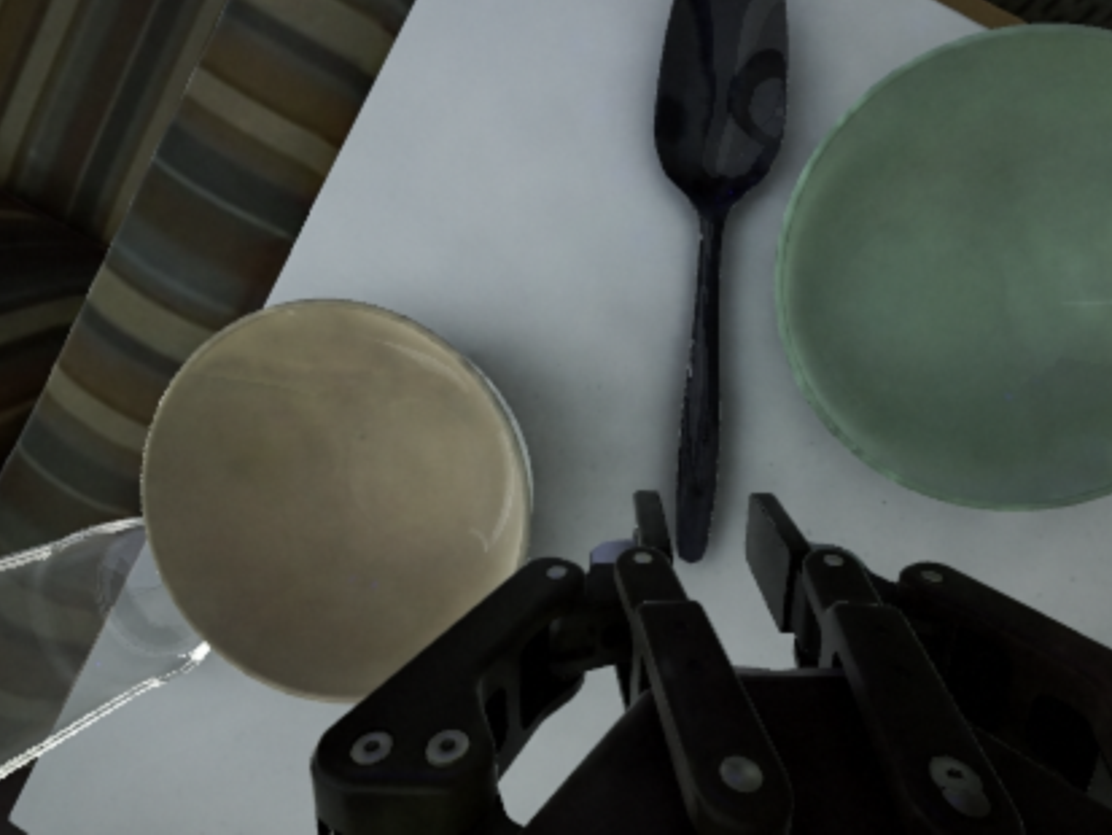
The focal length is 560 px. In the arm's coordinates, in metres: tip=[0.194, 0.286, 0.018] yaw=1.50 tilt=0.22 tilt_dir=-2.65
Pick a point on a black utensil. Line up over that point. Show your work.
Black utensil: at (733, 41)
Spot straight below the gripper: (691, 468)
Offset right in the image ≈ 0.011 m
Offset up in the image ≈ 0.177 m
Image right, in the arm's axes = (cos(yaw), sin(yaw)) = (cos(1.50), sin(1.50)) = (0.071, 0.997)
Image up, in the arm's axes = (-sin(yaw), cos(yaw)) = (-0.997, 0.071)
Move = offset right * image right + offset up * image up = 0.011 * (0.071, 0.997) + 0.177 * (-0.997, 0.071) = (-0.176, 0.024) m
New position = tip + move = (0.194, 0.286) + (-0.176, 0.024) = (0.018, 0.310) m
Distance to move = sqrt((-0.176)^2 + 0.024^2) = 0.178 m
Lined up to begin with (within 0.02 m)? 0.178 >= 0.02, so no
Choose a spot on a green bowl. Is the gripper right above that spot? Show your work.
Green bowl: at (1062, 338)
Spot straight below the gripper: (691, 468)
Offset right in the image ≈ 0.146 m
Offset up in the image ≈ 0.059 m
Image right, in the arm's axes = (cos(yaw), sin(yaw)) = (cos(1.50), sin(1.50)) = (0.071, 0.997)
Image up, in the arm's axes = (-sin(yaw), cos(yaw)) = (-0.997, 0.071)
Move = offset right * image right + offset up * image up = 0.146 * (0.071, 0.997) + 0.059 * (-0.997, 0.071) = (-0.048, 0.150) m
New position = tip + move = (0.194, 0.286) + (-0.048, 0.150) = (0.146, 0.436) m
Distance to move = sqrt((-0.048)^2 + 0.150^2) = 0.157 m
Lined up (within 0.02 m)? 0.157 >= 0.02, so no
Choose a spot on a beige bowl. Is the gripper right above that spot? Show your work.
Beige bowl: at (332, 494)
Spot straight below the gripper: (691, 468)
Offset right in the image ≈ -0.173 m
Offset up in the image ≈ -0.021 m
Image right, in the arm's axes = (cos(yaw), sin(yaw)) = (cos(1.50), sin(1.50)) = (0.071, 0.997)
Image up, in the arm's axes = (-sin(yaw), cos(yaw)) = (-0.997, 0.071)
Move = offset right * image right + offset up * image up = -0.173 * (0.071, 0.997) + (-0.021) * (-0.997, 0.071) = (0.009, -0.174) m
New position = tip + move = (0.194, 0.286) + (0.009, -0.174) = (0.203, 0.112) m
Distance to move = sqrt(0.009^2 + (-0.174)^2) = 0.174 m
Lined up (within 0.02 m)? 0.174 >= 0.02, so no
